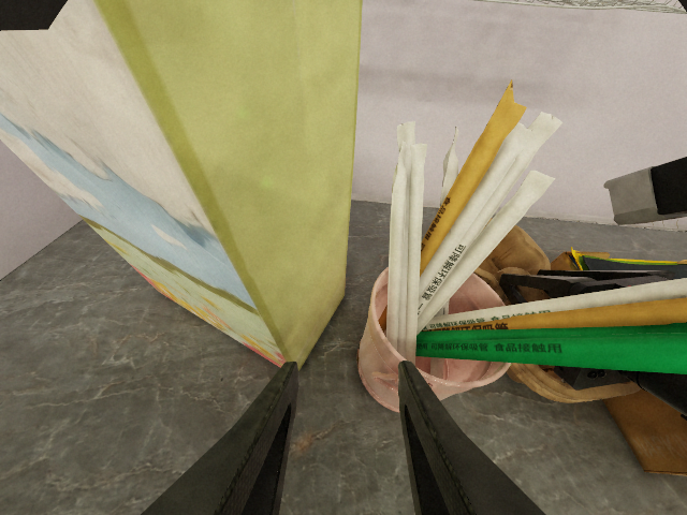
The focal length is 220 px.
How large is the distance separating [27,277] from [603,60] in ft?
2.608

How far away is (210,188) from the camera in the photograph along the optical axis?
0.064 metres

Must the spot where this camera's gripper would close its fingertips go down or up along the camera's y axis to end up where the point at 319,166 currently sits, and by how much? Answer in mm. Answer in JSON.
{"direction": "up", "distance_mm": 95}

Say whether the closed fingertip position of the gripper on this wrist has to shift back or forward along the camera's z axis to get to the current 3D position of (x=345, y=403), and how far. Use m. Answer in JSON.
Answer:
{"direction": "forward", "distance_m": 0.116}

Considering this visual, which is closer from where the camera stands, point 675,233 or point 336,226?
point 336,226

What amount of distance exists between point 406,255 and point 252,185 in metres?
0.120

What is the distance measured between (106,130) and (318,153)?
73mm

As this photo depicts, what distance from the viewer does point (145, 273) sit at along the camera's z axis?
0.769ft

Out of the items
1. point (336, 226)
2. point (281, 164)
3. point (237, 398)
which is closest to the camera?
point (281, 164)

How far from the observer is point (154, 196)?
7.6 centimetres

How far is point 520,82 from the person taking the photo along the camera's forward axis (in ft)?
1.025

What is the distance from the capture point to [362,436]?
19.8 cm

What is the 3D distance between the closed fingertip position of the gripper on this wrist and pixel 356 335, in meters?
0.166

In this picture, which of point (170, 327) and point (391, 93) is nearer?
point (170, 327)

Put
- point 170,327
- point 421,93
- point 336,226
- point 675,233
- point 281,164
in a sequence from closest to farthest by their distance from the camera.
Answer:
point 281,164
point 336,226
point 170,327
point 421,93
point 675,233

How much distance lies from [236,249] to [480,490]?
0.091 meters

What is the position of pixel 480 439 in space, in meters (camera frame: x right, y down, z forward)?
(0.122, 0.162, 0.200)

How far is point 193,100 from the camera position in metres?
0.052

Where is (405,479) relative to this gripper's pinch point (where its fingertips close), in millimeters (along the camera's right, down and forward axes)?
(48, 131, 85)

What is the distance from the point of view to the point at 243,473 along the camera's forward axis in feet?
0.162

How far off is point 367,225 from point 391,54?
0.777 ft

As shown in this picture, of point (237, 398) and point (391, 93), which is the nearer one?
point (237, 398)

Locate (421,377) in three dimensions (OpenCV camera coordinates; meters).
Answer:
(0.029, 0.044, 0.082)

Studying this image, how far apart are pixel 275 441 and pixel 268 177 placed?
95mm

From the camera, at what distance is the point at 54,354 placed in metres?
0.231

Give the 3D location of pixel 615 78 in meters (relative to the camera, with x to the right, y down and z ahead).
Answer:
(0.365, -0.240, 0.300)

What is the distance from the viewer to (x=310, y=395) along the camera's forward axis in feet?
0.710
